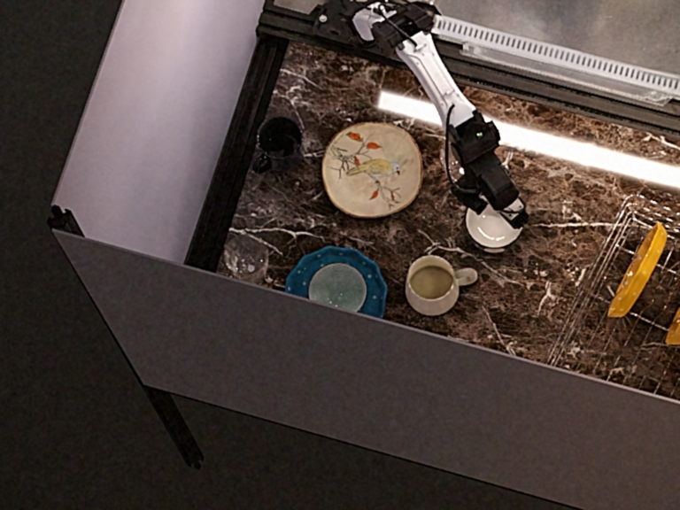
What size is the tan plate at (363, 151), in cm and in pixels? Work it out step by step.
True span ≈ 19.5 cm
Opposite edges: (321, 170), (422, 170)
Span in the image = 422 - 321 = 101 px
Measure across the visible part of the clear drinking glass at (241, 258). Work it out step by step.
True span ≈ 8.5 cm
Opposite edges: (224, 258), (268, 258)
Span in the image = 268 - 224 = 44 px
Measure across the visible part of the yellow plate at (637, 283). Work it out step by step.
True span ≈ 18.8 cm
Opposite edges: (615, 316), (663, 226)
Span in the image = √((663 - 615)² + (316 - 226)²) = 102 px
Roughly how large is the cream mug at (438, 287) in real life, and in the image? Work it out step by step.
True span ≈ 11.0 cm
Opposite edges: (428, 315), (447, 262)
Span in the image = √((447 - 428)² + (315 - 262)²) = 56 px
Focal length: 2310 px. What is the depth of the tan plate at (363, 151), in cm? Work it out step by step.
Depth = focal length · true span / span in the image = 2310 · 19.5 / 101 = 446.0 cm
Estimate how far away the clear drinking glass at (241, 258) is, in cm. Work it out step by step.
Depth = focal length · true span / span in the image = 2310 · 8.5 / 44 = 446.2 cm
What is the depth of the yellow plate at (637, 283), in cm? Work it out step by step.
Depth = focal length · true span / span in the image = 2310 · 18.8 / 102 = 425.8 cm
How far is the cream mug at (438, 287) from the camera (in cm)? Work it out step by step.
Depth = focal length · true span / span in the image = 2310 · 11.0 / 56 = 453.8 cm
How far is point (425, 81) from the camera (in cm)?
411.2
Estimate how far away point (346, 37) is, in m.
4.559
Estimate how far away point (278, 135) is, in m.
4.531
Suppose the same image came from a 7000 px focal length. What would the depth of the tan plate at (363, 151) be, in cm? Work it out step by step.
Depth = focal length · true span / span in the image = 7000 · 19.5 / 101 = 1351.5 cm
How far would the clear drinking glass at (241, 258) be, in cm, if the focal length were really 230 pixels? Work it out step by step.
Depth = focal length · true span / span in the image = 230 · 8.5 / 44 = 44.4 cm
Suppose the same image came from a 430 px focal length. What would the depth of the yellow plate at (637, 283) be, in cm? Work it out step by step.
Depth = focal length · true span / span in the image = 430 · 18.8 / 102 = 79.3 cm
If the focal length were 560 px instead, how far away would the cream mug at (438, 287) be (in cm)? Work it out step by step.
Depth = focal length · true span / span in the image = 560 · 11.0 / 56 = 110.0 cm
